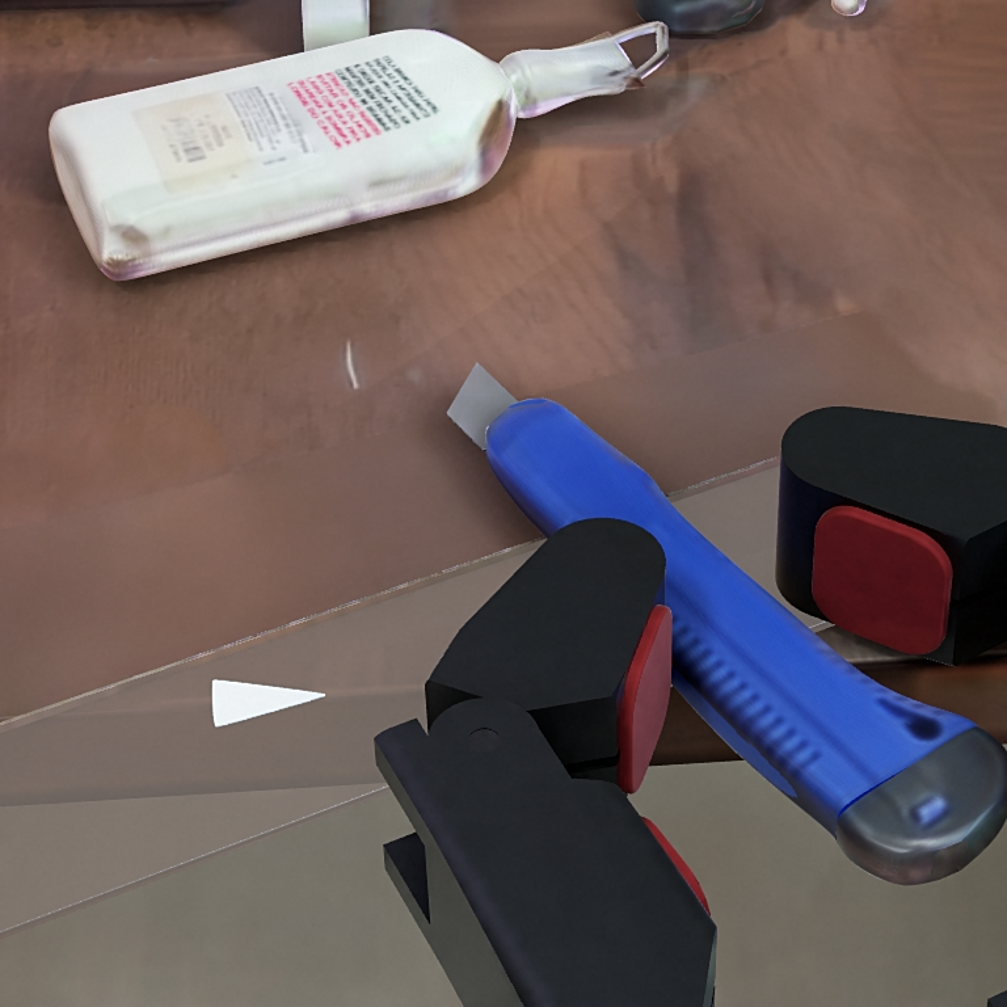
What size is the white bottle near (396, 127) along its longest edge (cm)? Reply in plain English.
Around 10.9 centimetres long.
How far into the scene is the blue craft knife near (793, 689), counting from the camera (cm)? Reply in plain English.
It's about 63.3 centimetres away.
